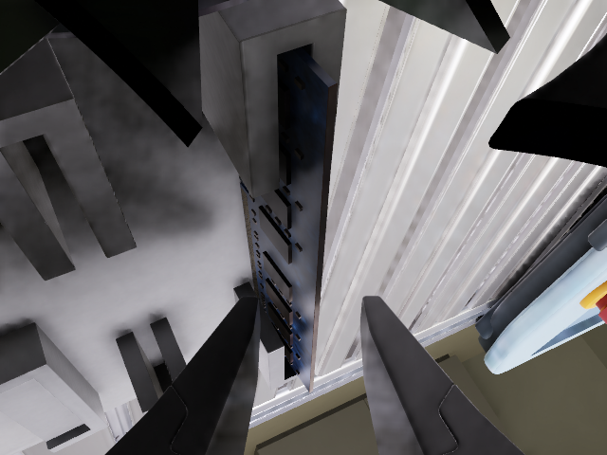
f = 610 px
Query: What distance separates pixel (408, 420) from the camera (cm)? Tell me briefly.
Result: Approximately 10.0cm.
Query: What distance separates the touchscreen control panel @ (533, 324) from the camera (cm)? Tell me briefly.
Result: Approximately 33.5cm.
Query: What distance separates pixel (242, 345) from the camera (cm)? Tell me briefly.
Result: Approximately 12.0cm.
